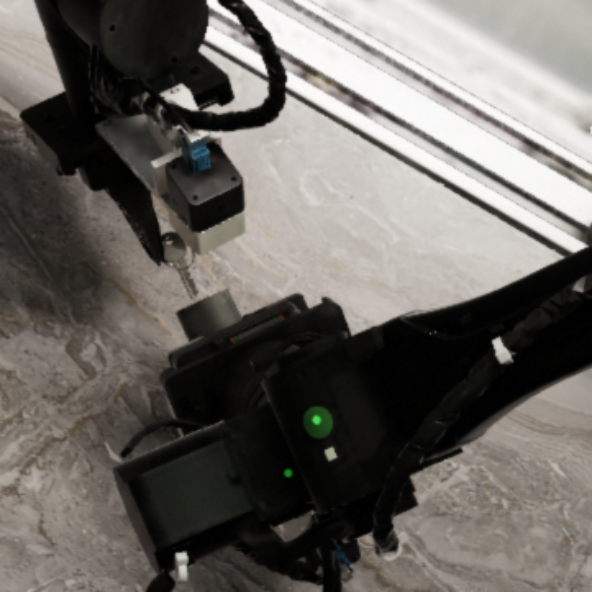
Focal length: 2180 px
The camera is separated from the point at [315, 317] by 114 centimetres.
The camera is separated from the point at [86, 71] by 113 centimetres.
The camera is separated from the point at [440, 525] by 129 centimetres.
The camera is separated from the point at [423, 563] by 128 centimetres.
